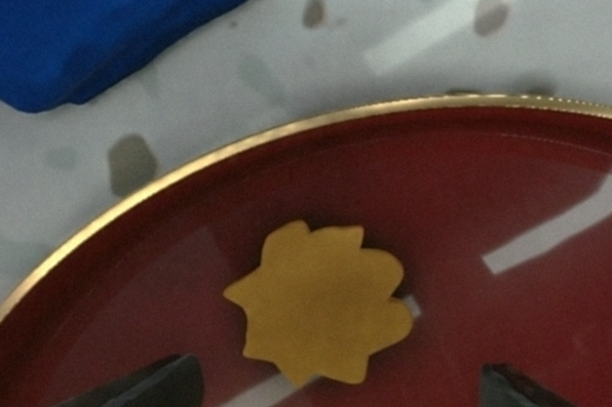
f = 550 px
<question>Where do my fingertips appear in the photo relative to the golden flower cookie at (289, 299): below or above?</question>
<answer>Below</answer>
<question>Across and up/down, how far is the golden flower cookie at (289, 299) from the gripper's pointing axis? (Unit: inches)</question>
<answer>0.5 inches left, 0.5 inches down</answer>
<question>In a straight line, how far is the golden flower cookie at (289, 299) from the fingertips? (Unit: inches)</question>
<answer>1.2 inches</answer>
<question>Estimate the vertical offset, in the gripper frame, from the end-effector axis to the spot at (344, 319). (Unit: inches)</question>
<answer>0.7 inches down</answer>
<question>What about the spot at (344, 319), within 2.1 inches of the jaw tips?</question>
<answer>Yes</answer>
